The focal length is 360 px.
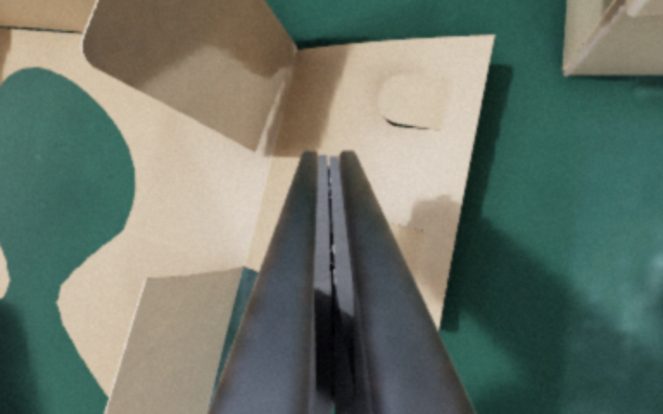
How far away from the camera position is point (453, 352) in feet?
0.464

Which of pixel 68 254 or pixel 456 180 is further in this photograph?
pixel 68 254

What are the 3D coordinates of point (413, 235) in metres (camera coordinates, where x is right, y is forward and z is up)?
(0.029, 0.131, -0.009)

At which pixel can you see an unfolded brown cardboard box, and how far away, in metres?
(232,157), 0.174 metres

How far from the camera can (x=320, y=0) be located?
0.168m

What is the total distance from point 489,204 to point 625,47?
0.212 ft

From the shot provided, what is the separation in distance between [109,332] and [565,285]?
8.25 inches

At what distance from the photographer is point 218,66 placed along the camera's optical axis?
0.124 meters

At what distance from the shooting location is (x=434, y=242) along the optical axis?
0.425 ft

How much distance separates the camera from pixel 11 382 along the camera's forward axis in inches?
8.07

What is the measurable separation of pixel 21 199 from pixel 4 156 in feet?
0.118

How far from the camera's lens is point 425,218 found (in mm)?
131

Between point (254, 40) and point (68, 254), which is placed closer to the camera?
point (254, 40)

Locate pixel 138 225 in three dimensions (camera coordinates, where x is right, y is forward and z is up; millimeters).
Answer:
(-103, 188, -9)

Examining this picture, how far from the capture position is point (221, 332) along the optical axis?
0.530ft

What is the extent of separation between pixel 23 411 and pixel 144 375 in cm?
14.2

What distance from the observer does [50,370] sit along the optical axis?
0.647ft
